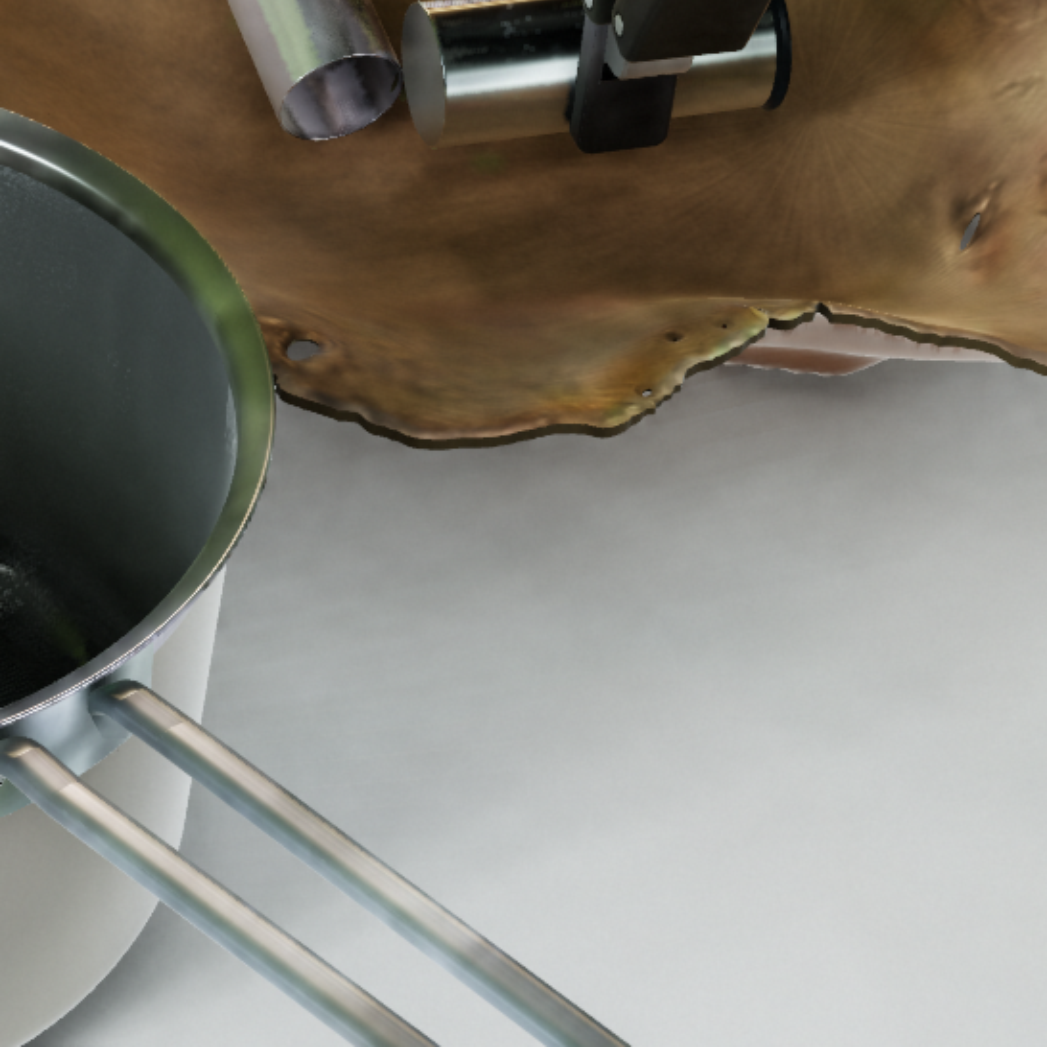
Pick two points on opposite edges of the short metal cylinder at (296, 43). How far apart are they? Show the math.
True size ≈ 2.9 cm
Edges: (254, 63), (373, 9)
Size in the image = √((373 − 254)² + (63 − 9)²) = 131 px
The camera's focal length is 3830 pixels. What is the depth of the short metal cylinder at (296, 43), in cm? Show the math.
Distance = focal length × true size / size in the image = 3830 × 2.9 / 131 = 84.8 cm
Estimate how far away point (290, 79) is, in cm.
84.8
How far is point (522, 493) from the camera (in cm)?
80.4
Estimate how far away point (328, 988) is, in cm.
55.3
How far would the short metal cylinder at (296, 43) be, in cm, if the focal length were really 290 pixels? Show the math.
Distance = focal length × true size / size in the image = 290 × 2.9 / 131 = 6.4 cm
